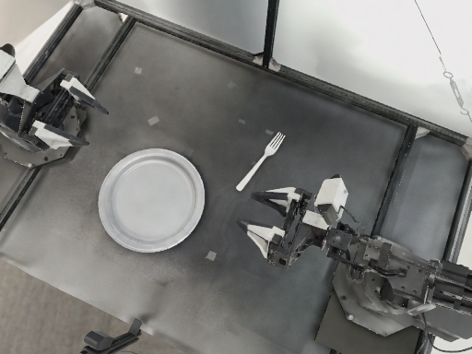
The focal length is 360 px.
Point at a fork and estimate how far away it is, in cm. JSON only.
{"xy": [270, 151], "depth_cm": 93.8}
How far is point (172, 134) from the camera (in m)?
0.96
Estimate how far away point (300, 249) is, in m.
0.60
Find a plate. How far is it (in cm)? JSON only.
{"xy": [145, 181], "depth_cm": 92.3}
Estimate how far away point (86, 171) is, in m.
0.94
